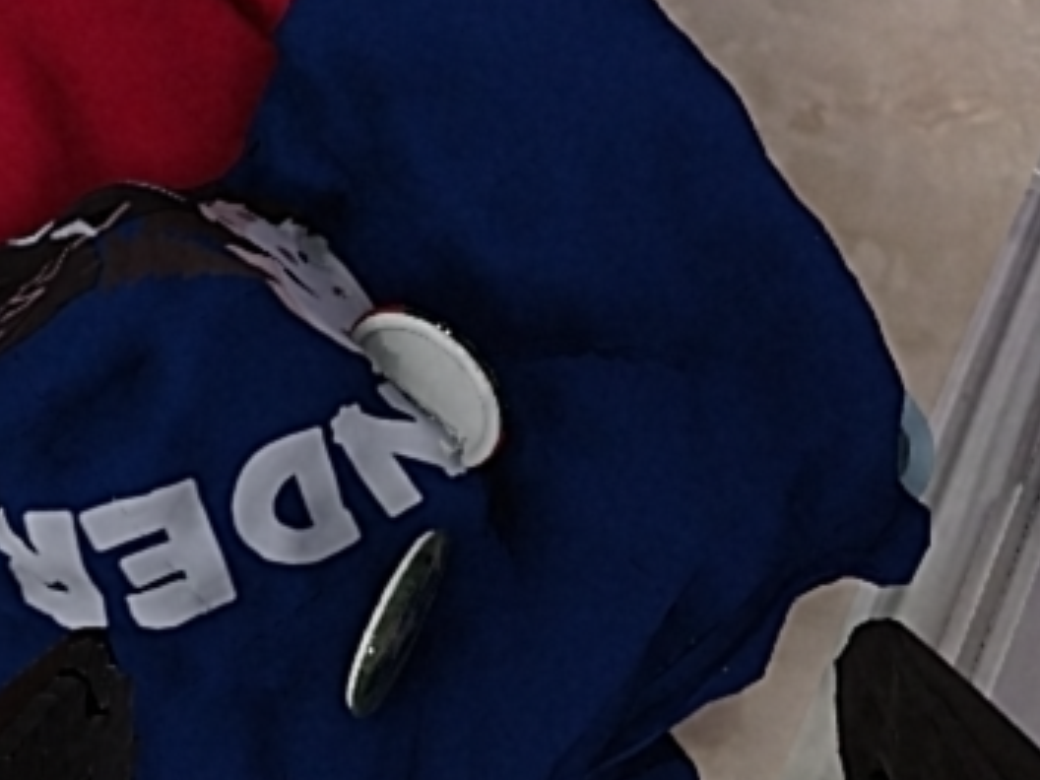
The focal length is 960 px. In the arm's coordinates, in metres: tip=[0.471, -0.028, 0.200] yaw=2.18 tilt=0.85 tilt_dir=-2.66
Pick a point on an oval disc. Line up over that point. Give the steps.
Oval disc: at (406, 338)
Going straight down, the gripper lands at: (421, 602)
Gap right in the image ≈ -0.005 m
Gap up in the image ≈ 0.058 m
Image right, in the arm's axes = (cos(yaw), sin(yaw)) = (cos(2.18), sin(2.18)) = (-0.572, 0.820)
Image up, in the arm's axes = (-sin(yaw), cos(yaw)) = (-0.820, -0.572)
Move = gap right × image right + gap up × image up = -0.005 × (-0.572, 0.820) + 0.058 × (-0.820, -0.572) = (-0.045, -0.037) m
New position = tip + move = (0.471, -0.028) + (-0.045, -0.037) = (0.426, -0.065) m
Length of the move = √((-0.045)² + (-0.037)²) = 0.058 m
Lined up already (within 0.02 m)? 0.058 ≥ 0.02, so no
